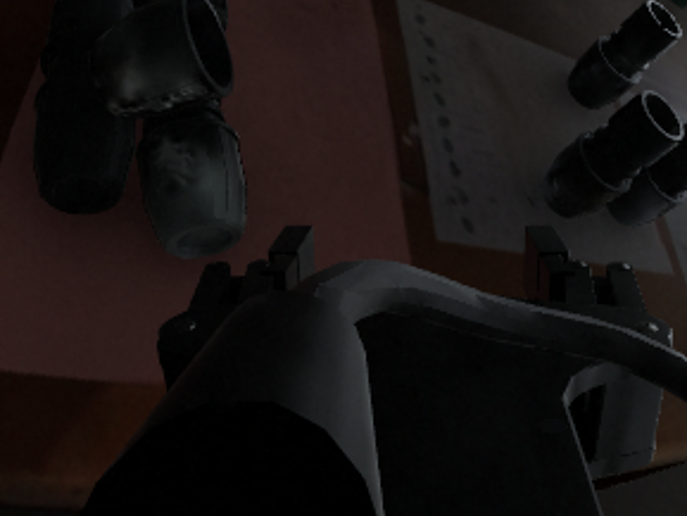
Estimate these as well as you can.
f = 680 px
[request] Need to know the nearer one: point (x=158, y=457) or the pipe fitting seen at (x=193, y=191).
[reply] It looks like point (x=158, y=457) is nearer.
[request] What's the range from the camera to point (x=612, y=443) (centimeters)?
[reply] 10.5 centimeters from the camera.
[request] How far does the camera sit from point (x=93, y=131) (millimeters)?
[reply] 252 millimeters or so.
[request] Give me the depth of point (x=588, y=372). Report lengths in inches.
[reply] Estimated at 3.8 inches.
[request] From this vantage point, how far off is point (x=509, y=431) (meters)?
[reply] Its depth is about 0.083 meters.
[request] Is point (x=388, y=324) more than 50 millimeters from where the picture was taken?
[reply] yes
